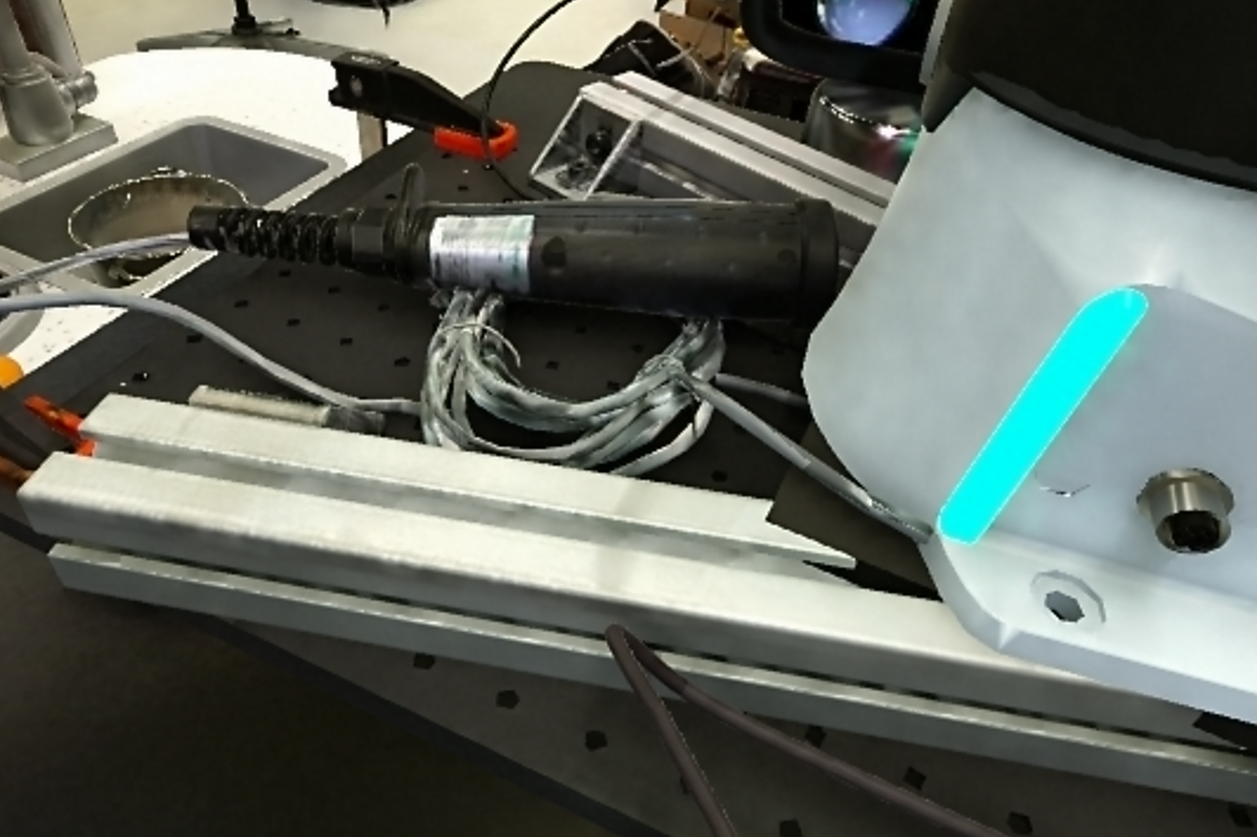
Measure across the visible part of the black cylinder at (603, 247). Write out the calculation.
Real size ~ 24.8 cm
Edge pixels: (189, 214), (838, 267)
Size in pixels = sqrt((838 - 189)**2 + (267 - 214)**2) = 651 px
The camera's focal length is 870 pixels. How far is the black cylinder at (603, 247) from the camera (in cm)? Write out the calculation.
Depth = focal length * real size / size in pixels = 870 * 24.8 / 651 = 33.1 cm
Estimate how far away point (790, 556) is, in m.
0.222
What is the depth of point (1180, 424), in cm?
18.1
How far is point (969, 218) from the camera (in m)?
0.200
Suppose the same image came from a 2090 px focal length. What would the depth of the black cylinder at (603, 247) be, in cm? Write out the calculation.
Depth = focal length * real size / size in pixels = 2090 * 24.8 / 651 = 79.6 cm
